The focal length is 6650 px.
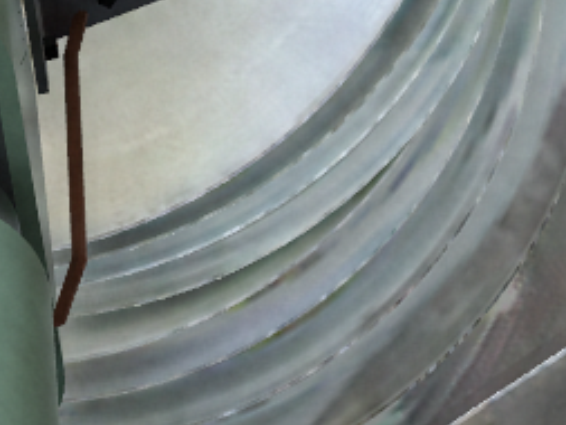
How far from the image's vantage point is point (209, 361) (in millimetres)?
1743

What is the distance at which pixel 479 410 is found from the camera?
1589 millimetres

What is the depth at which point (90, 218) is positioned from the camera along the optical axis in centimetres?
169.7

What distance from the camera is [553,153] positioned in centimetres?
178.8

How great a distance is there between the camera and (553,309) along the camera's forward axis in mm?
1918

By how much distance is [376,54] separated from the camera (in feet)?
5.623

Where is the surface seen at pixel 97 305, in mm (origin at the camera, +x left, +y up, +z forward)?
(48, -24, 1723)

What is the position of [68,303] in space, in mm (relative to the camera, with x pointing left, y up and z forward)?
(38, -16, 1169)

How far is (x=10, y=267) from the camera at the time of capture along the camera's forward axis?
3.682 ft

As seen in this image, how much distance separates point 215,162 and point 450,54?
7.7cm

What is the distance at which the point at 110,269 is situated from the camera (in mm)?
1714

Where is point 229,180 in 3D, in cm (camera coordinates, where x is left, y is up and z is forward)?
(1.4, 0.8, 170.9)

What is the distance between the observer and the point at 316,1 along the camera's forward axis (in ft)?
5.621

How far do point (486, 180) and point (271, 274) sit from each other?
2.75 inches
